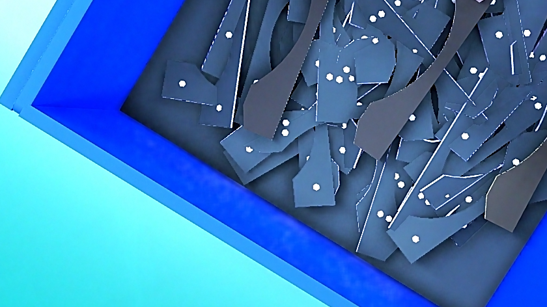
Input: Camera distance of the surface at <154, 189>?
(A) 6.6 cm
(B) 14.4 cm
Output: B
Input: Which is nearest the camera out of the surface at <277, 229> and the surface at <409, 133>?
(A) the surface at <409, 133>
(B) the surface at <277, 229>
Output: B
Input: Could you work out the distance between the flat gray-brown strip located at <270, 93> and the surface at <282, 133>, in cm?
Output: 1.1 cm
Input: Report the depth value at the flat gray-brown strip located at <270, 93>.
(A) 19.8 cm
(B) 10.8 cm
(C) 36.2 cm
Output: A
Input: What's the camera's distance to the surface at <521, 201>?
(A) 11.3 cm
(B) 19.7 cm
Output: B
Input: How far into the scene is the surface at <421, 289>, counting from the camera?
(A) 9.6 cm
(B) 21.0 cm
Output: B
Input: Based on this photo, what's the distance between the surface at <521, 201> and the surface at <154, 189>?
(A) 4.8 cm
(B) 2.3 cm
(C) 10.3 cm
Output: C
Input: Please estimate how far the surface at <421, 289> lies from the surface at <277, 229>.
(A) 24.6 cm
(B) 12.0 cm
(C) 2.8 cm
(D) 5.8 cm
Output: D
